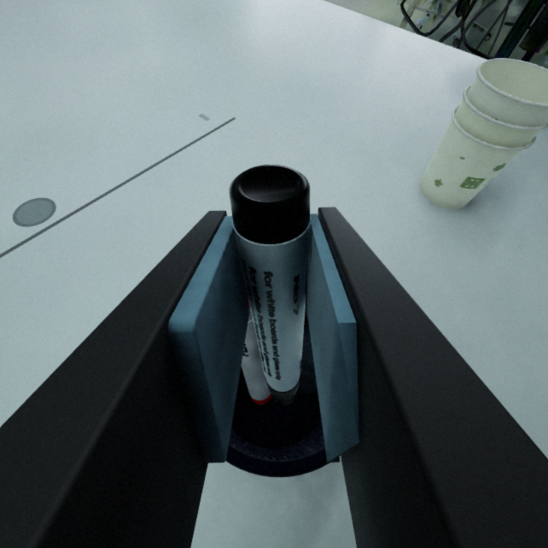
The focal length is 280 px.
> Can you see whether the paper cup located at [503, 133] or the whiteboard marker located at [277, 311] is farther from the camera? Use a full sentence.
Of the paper cup located at [503, 133] and the whiteboard marker located at [277, 311], the one with the larger depth is the paper cup.
> Answer this for the image: the point at [504, 539] closer to the camera than the point at [266, 178]?
yes
> How far is the whiteboard marker located at [277, 311] located from the paper cup located at [503, 133]? In cm, please. Use a full sentence.
The vector from the whiteboard marker located at [277, 311] to the paper cup located at [503, 133] has a length of 27.7 centimeters.
> Need depth of the point at [439, 160] from the camera. In cm, please. Use a full sentence.
The picture puts the point at [439, 160] at a depth of 28.1 centimeters.
> So how far is the point at [483, 105] from the point at [129, 443]? In cm, please. Use a full sentence.
Measured point to point, the point at [483, 105] and the point at [129, 443] are 31.3 centimeters apart.
> Please tell me the depth of the point at [267, 283] as seen from the camera. In cm, please. Use a full sentence.
Measured from the camera, the point at [267, 283] is 6.3 centimeters away.
> Distance from camera: which is greater, the point at [483, 105] or the point at [159, 492]? Use a full sentence.
Ranking the point at [483, 105] and the point at [159, 492] by depth, the farther comes out as the point at [483, 105].
> Find the depth of the point at [129, 443]. In cm, please. Use a full sentence.
The camera is separated from the point at [129, 443] by 2.4 centimeters.
